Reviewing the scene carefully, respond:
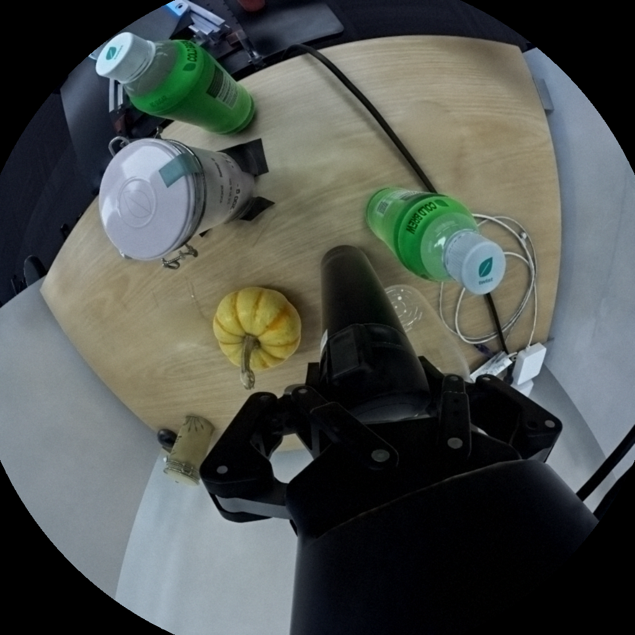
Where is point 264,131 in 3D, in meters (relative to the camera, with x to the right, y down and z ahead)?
(-0.064, -0.225, 0.225)

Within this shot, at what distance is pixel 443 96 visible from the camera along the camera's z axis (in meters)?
0.183

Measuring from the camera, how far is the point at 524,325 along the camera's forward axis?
36.0 centimetres

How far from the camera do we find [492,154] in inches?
8.50

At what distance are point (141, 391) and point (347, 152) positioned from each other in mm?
687

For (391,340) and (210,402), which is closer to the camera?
(391,340)

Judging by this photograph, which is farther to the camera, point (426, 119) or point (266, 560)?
point (266, 560)

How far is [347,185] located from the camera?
0.858 feet

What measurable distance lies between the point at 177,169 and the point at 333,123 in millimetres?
206

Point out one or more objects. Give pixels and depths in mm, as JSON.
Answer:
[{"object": "olive green canister", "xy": [180, 469], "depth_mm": 395}, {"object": "white canister", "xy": [160, 215], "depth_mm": 125}, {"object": "yellow pumpkin", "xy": [243, 328], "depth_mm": 295}, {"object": "green bottle", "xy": [433, 221], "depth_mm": 124}]

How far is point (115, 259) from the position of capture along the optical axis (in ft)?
1.012

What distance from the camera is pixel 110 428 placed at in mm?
482

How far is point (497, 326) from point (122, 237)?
1.701 ft

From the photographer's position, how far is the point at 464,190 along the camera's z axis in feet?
0.821

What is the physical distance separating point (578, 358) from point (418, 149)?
0.530 metres

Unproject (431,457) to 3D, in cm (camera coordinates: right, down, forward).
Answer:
(3.8, 4.6, 6.4)

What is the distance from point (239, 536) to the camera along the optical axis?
471mm

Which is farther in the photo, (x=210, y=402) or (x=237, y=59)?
(x=210, y=402)
